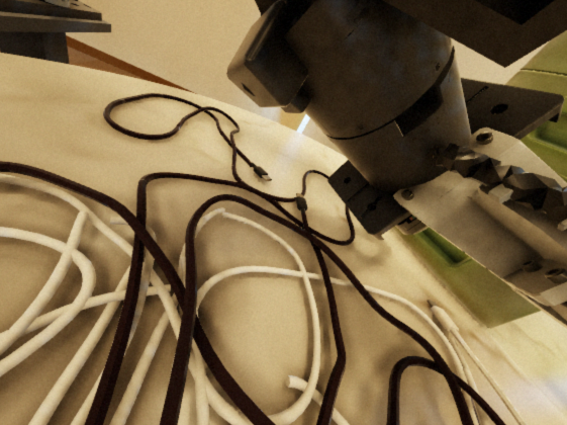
<question>Taking depth into account, what's the distance between the surface at column 314, row 91 and the long black cable at column 144, row 183 (millimeters)?</question>
<answer>About 100 mm.</answer>
<question>What is the distance between the camera and the white cable at column 523, row 423 (millimeters)?</question>
<answer>About 109 mm.</answer>
<question>Determine whether the long black cable at column 144, row 183 or the surface at column 204, row 196 is closer to the camera.</question>
<answer>The long black cable at column 144, row 183.</answer>
<question>What distance separates the surface at column 168, row 157 from the camera (millimeters)?</question>
<answer>About 149 mm.</answer>
<question>Which object has the greater depth, the surface at column 285, row 92 or the surface at column 563, row 163?</question>
<answer>The surface at column 563, row 163.</answer>
<question>From this vantage point, how far off is the surface at column 160, row 121 (millimeters)?</question>
<answer>About 180 mm.</answer>
<question>Report the depth value at the surface at column 314, row 91. I need it in millimeters.</question>
<answer>About 68 mm.</answer>
